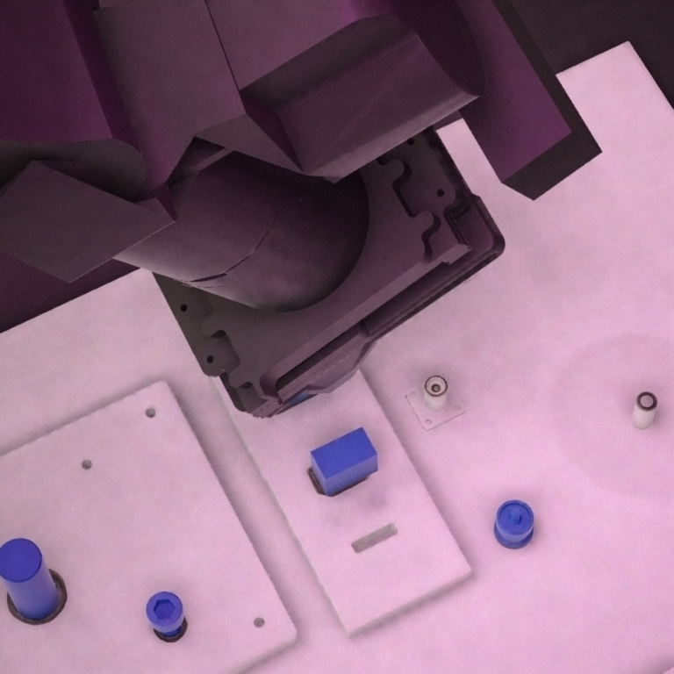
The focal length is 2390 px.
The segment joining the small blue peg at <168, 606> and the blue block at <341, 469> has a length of 3.1 inches.
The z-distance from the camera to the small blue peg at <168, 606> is 33.0 inches.
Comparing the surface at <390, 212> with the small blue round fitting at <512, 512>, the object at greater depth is the small blue round fitting at <512, 512>.
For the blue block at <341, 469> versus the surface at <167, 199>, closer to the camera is the surface at <167, 199>.
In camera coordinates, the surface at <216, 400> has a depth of 35.2 inches.
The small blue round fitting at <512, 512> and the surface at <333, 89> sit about 10.3 inches from each other.
